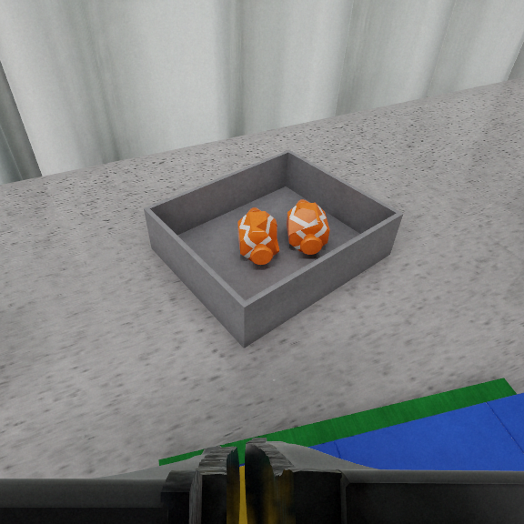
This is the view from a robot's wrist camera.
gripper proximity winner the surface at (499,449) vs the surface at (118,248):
The surface at (499,449)
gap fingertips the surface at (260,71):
0.42 m
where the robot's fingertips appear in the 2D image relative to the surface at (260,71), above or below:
Below
